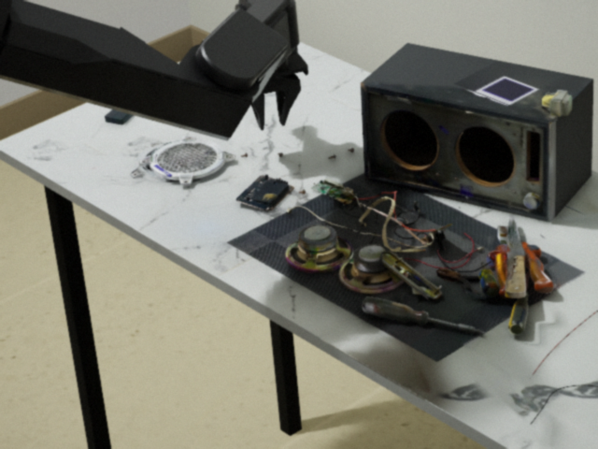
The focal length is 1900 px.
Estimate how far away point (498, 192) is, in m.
2.588
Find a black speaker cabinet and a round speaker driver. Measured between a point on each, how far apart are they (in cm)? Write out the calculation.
Black speaker cabinet: pixel (468, 152), depth: about 272.1 cm
Round speaker driver: pixel (317, 239), depth: about 250.3 cm
Offset in the image plane: about 25.1 cm
Depth offset = 272.1 - 250.3 = 21.8 cm
Total distance = sqrt(offset in the image plane^2 + depth offset^2) = sqrt(25.1^2 + 21.8^2) = 33.2 cm
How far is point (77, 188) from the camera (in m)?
2.740
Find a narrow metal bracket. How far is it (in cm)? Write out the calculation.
Position in the image: (429, 295)
Edge pixels: (380, 256), (438, 298)
Size in the image = sqrt((438 - 380)^2 + (298 - 256)^2) = 72 px
Actual size: about 9.4 cm
Depth = focal length * actual size / size in the image = 1900 * 9.4 / 72 = 248.1 cm
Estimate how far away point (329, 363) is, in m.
3.680
